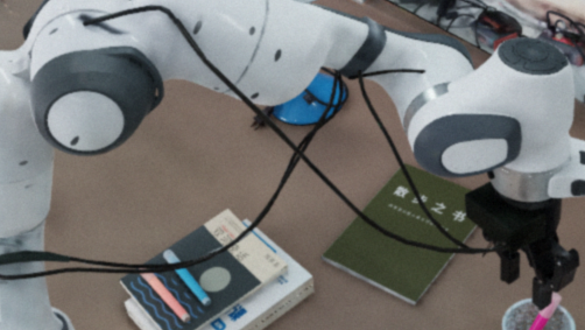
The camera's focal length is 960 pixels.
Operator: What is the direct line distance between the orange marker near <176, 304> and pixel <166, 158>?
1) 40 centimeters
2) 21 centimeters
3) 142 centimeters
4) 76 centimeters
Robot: 1)
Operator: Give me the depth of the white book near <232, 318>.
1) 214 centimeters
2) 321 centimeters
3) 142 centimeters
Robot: 3)
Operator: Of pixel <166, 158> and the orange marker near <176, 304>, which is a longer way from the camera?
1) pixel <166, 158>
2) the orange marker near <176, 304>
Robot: 1)
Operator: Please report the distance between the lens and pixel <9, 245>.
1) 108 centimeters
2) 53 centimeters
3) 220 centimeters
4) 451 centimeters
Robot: 1)
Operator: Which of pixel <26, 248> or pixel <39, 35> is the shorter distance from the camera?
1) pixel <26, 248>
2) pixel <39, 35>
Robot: 2)
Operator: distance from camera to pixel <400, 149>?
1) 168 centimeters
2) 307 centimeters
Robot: 1)
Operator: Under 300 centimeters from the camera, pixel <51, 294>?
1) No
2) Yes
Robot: 2)
